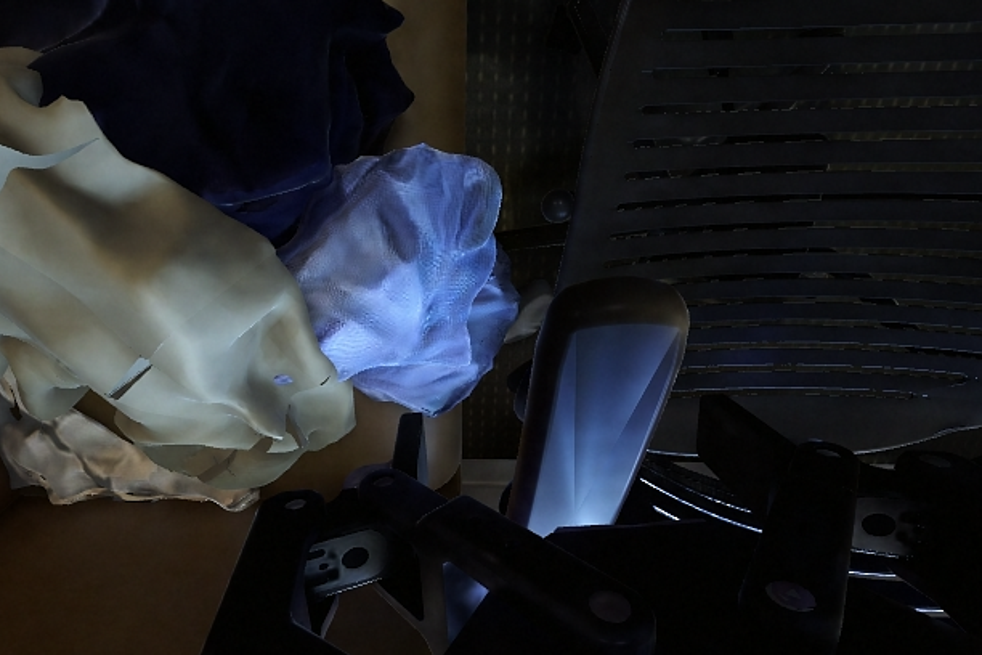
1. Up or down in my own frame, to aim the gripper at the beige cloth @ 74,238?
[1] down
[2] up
2
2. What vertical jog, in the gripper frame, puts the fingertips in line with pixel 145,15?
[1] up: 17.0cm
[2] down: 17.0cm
1
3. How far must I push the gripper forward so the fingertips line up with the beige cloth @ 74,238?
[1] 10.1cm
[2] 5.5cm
1
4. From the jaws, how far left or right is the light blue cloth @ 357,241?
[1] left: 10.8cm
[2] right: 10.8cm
1
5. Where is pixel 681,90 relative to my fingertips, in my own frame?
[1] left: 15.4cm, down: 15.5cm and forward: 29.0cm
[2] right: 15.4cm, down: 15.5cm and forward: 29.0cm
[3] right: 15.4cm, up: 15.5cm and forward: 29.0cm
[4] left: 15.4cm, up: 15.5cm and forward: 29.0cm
3
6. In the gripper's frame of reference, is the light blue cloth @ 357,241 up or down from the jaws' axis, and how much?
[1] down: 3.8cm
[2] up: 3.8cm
2
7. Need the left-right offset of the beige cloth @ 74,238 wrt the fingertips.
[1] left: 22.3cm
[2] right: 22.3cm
1
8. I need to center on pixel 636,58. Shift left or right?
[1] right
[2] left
1
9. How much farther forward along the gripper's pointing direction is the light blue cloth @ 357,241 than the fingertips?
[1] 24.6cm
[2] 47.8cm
1
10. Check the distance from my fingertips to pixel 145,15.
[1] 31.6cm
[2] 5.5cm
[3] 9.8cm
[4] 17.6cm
1
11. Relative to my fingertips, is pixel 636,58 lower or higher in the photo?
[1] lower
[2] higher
2
